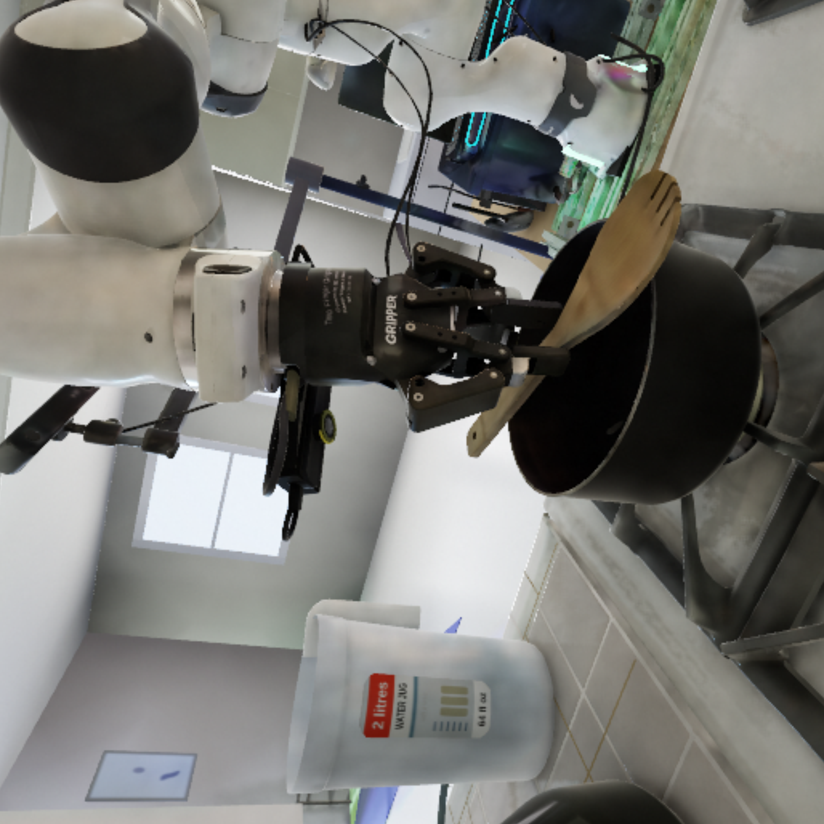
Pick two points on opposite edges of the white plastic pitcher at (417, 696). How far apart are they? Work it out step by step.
Real span ≈ 24.4 cm
Endpoints: (294, 696), (553, 696)
Span in the image = 553 − 294 = 259 px
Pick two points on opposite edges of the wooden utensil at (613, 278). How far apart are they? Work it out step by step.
Real span ≈ 10.8 cm
Endpoints: (580, 342), (669, 174)
Span in the image = √((669 − 580)² + (342 − 174)²) = 190 px
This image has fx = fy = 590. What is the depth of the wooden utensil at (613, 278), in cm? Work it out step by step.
Depth = focal length × real span / span in the image = 590 × 10.8 / 190 = 33.5 cm
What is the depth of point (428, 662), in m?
0.492
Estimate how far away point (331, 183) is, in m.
1.062
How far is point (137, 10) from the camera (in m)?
0.344
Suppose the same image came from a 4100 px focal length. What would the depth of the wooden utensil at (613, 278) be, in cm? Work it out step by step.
Depth = focal length × real span / span in the image = 4100 × 10.8 / 190 = 233.1 cm
